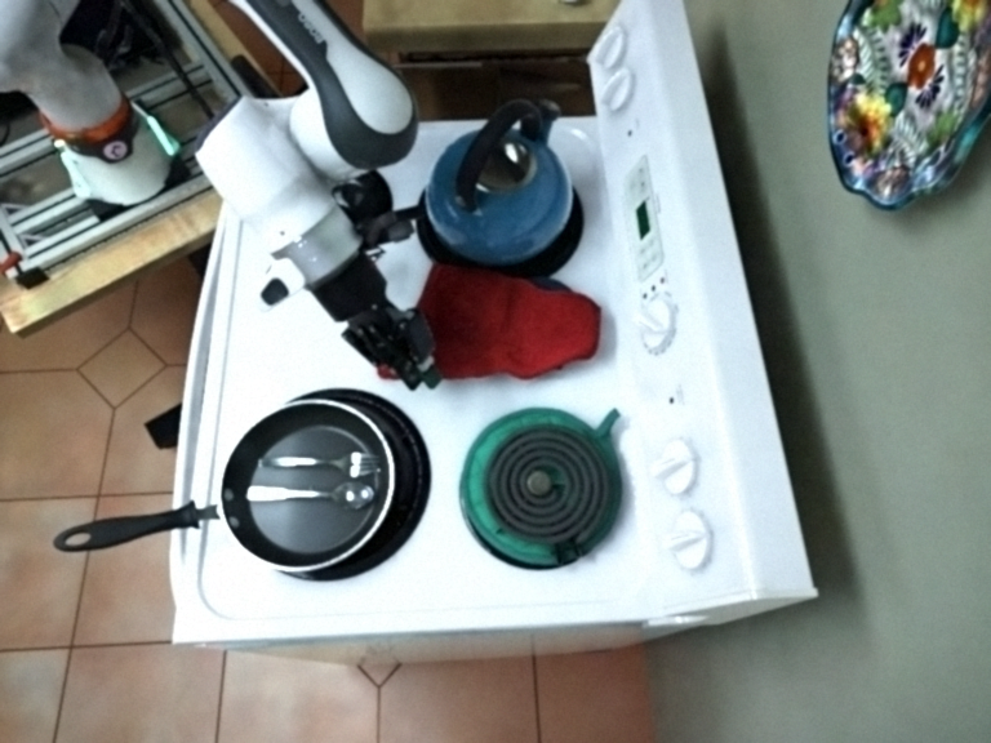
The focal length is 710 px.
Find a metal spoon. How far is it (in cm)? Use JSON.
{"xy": [361, 497], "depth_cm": 85.4}
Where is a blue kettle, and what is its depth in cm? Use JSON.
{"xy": [528, 210], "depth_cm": 92.2}
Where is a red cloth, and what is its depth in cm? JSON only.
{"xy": [488, 332], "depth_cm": 94.4}
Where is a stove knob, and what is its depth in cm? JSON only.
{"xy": [669, 471], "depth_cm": 69.5}
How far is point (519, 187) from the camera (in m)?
0.919
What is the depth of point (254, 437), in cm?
87.2
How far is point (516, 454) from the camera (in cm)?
85.8
